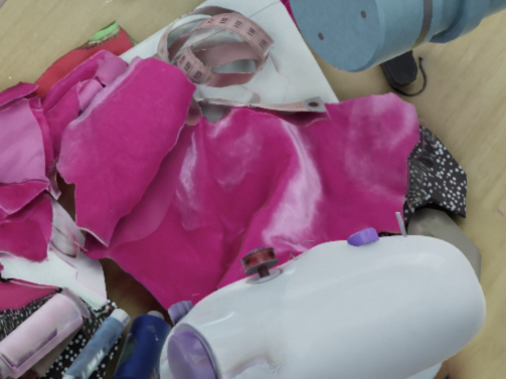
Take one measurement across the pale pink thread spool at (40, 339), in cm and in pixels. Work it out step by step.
Real size ≈ 2.3 cm
Edges: (25, 320), (50, 350)
Size in pixels = sqrt((50 - 25)^2 + (350 - 320)^2) = 39 px
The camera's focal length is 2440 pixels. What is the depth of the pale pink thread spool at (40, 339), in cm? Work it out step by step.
Depth = focal length * real size / size in pixels = 2440 * 2.3 / 39 = 143.9 cm
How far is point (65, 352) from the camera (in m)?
1.50
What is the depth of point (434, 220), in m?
1.59
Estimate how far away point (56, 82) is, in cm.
157.7
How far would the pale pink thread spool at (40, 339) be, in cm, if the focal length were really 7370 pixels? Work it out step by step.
Depth = focal length * real size / size in pixels = 7370 * 2.3 / 39 = 434.6 cm
